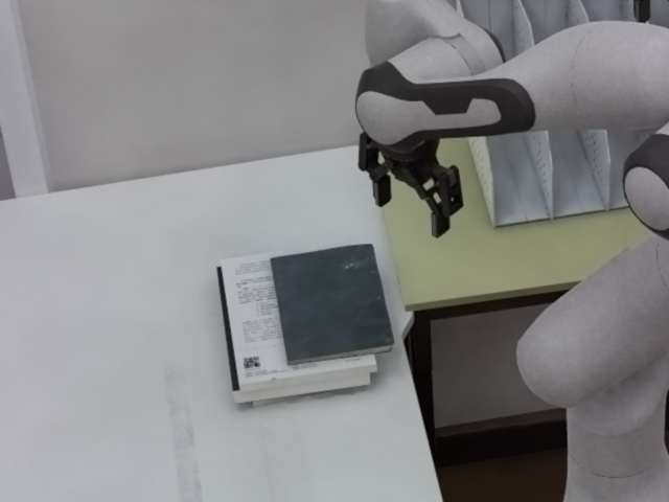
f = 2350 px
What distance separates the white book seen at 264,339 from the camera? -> Approx. 3.14 m.
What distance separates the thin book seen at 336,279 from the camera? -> Approx. 3.21 m.
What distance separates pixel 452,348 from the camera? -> Approx. 3.84 m.
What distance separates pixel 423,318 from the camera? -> Approx. 3.27 m.
